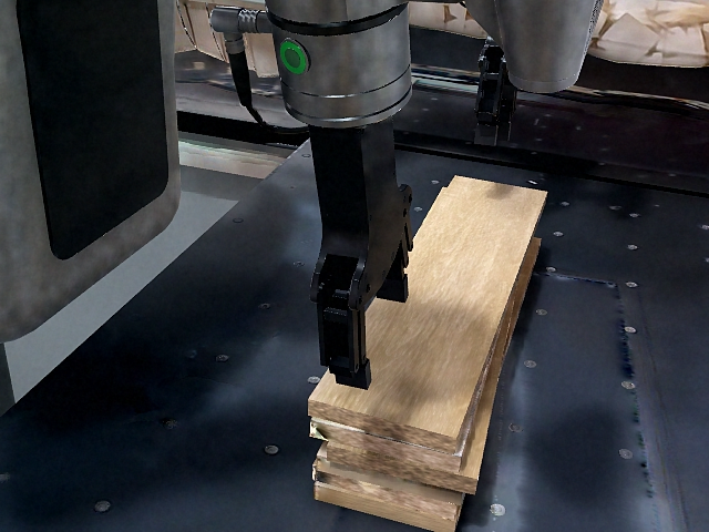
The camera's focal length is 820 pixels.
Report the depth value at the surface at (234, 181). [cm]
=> 122.6
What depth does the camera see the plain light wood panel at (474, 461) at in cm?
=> 47.4
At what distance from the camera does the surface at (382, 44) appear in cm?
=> 31.6
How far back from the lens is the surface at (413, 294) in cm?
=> 58.9
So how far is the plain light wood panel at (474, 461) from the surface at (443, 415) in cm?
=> 3.3
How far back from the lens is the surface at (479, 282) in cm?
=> 60.9
